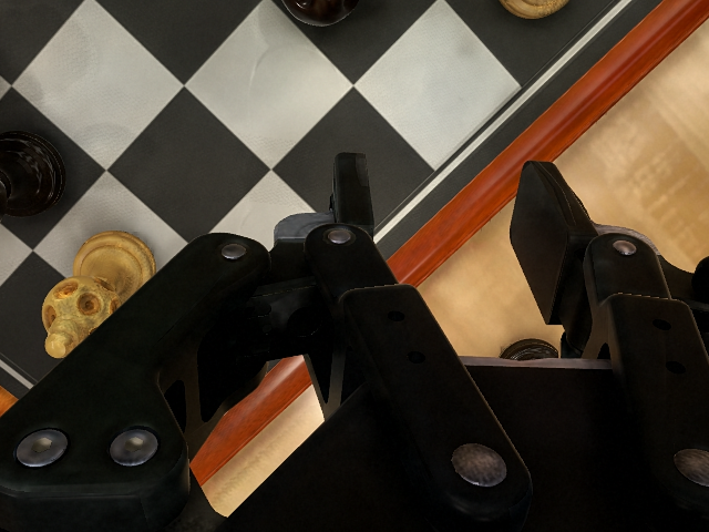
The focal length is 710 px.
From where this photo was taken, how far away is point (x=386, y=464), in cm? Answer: 8.4cm
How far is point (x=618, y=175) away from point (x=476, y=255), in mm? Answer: 61mm
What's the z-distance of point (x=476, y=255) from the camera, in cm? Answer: 28.0cm
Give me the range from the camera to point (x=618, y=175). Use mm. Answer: 274mm
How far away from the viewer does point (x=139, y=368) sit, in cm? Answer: 9.1cm
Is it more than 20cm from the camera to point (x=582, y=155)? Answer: yep
